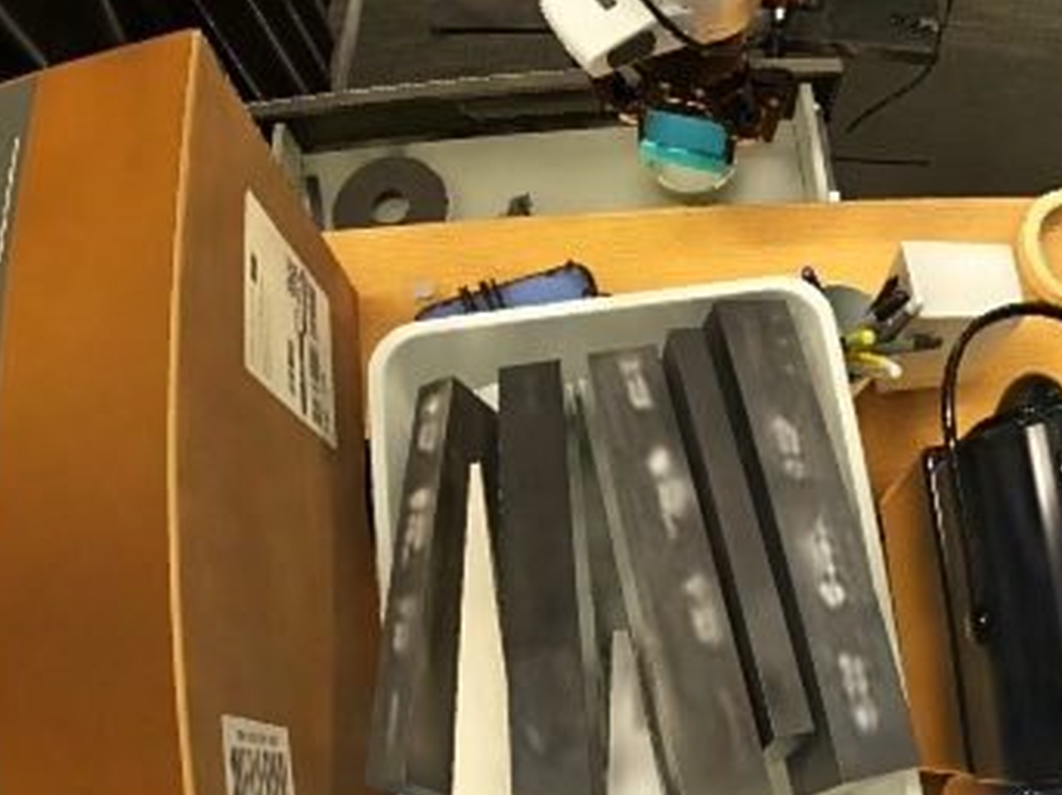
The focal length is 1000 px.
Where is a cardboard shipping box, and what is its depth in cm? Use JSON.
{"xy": [143, 369], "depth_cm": 38.6}
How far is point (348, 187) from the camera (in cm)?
93.3
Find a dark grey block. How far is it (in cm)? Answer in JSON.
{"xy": [673, 669], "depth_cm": 45.1}
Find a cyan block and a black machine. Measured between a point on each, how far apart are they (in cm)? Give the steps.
Cyan block: at (698, 140), depth ≈ 72.4 cm
Black machine: at (1057, 632), depth ≈ 42.4 cm
Gap in the image plane ≈ 32.9 cm
Depth gap = 72.4 − 42.4 = 30.0 cm
Total distance = √(gap in the image plane² + depth gap²) = √(32.9² + 30.0²) = 44.5 cm
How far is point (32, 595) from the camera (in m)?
0.355
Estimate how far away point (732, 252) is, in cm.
73.8
